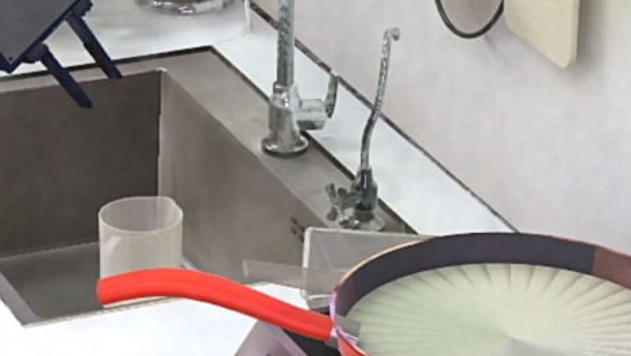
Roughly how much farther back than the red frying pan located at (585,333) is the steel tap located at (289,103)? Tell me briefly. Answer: Around 0.6 metres deeper.
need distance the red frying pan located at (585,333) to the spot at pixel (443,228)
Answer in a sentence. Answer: That's roughly 0.5 metres.
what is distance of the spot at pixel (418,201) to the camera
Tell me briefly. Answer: Approximately 3.5 metres.
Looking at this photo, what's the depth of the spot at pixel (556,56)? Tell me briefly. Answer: 3.3 metres.
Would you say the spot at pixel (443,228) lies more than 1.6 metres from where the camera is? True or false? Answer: true
